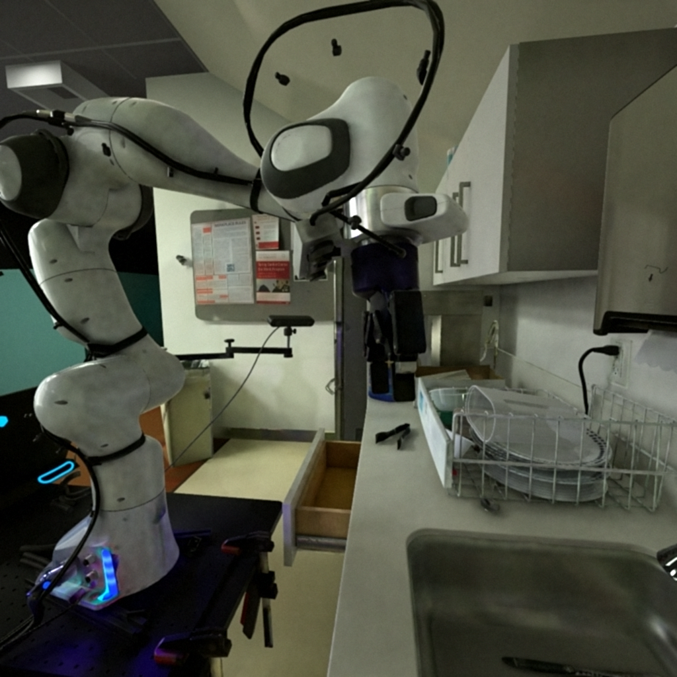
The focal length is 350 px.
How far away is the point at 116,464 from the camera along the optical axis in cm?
55.2

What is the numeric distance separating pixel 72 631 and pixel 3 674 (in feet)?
0.26

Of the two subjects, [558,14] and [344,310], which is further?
[344,310]

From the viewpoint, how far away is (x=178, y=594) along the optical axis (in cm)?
60.9

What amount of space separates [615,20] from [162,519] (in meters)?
1.37

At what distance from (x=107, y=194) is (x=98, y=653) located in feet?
2.25

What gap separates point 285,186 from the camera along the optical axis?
378mm

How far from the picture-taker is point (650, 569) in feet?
1.87

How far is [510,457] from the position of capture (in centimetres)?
75.7

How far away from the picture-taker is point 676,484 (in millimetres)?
669

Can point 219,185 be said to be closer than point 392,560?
Yes

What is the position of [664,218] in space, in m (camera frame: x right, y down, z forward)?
(0.432, -0.159, 0.459)

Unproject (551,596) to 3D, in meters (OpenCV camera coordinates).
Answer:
(0.375, 0.453, 0.609)

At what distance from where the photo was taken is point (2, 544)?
0.75 m

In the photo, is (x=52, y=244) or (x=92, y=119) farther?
(x=52, y=244)

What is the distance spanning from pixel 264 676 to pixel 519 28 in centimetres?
207.9

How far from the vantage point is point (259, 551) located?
0.70m
